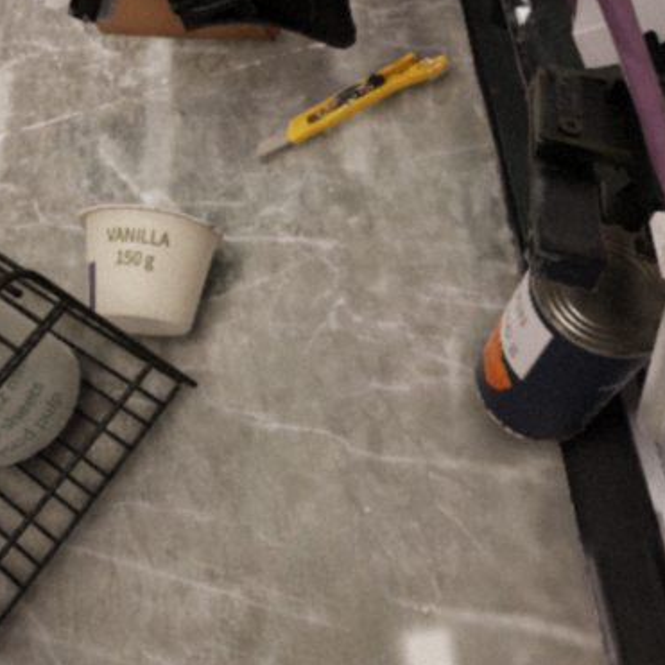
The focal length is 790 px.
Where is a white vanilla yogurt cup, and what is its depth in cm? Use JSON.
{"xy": [164, 275], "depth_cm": 49.7}
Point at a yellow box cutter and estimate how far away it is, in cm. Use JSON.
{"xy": [302, 129], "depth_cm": 59.2}
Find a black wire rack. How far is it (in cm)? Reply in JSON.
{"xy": [4, 284], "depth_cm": 36.8}
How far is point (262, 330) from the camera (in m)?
0.533
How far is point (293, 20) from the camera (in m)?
0.495
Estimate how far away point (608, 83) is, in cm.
28.8
